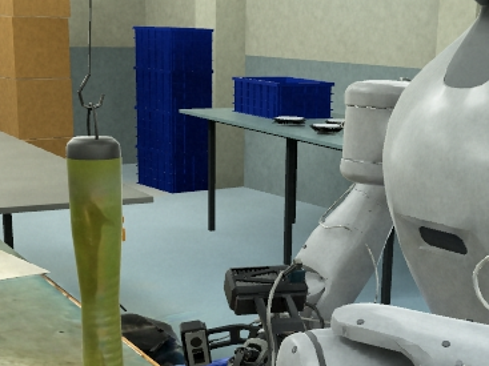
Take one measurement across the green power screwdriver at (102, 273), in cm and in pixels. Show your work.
Real size ≈ 3.5 cm
Edge pixels: (77, 275), (121, 273)
Size in the image = √((121 - 77)² + (275 - 273)²) = 44 px
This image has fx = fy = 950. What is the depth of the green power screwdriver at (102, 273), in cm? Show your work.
Depth = focal length × real size / size in the image = 950 × 3.5 / 44 = 75.6 cm
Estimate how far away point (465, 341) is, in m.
0.606
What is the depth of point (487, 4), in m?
0.909
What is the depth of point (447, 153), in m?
0.878
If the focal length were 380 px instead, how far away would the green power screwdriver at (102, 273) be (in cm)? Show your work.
Depth = focal length × real size / size in the image = 380 × 3.5 / 44 = 30.2 cm
